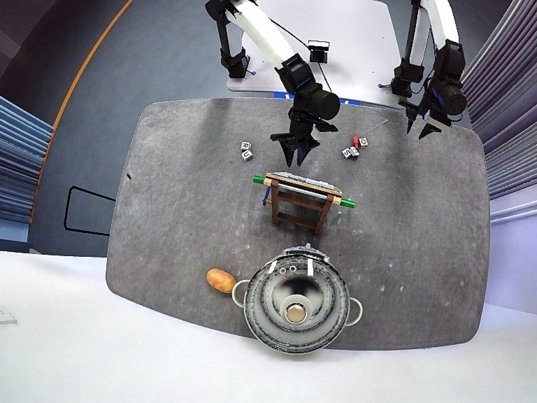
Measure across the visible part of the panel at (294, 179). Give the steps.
Physical size ≈ 17.2 cm
Edges: (267, 172), (341, 192)
Apparent size = √((341 − 267)² + (192 − 172)²) = 77 px
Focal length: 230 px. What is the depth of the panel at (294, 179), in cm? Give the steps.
Distance = focal length × physical size / apparent size = 230 × 17.2 / 77 = 51.4 cm
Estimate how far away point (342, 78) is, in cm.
72.3
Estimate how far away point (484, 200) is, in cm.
56.5
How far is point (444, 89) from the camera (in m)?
0.36
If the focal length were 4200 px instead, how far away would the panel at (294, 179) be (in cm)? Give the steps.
Distance = focal length × physical size / apparent size = 4200 × 17.2 / 77 = 938.2 cm
